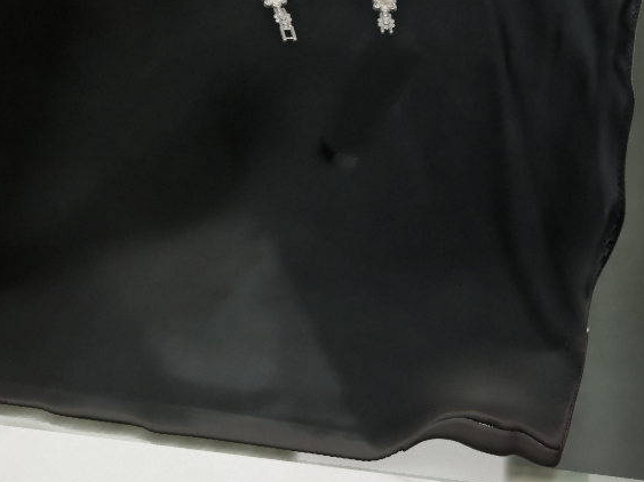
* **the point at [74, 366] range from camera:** 6.6 feet
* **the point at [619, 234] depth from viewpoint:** 7.0 feet
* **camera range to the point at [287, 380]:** 6.7 feet
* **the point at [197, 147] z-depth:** 7.0 feet
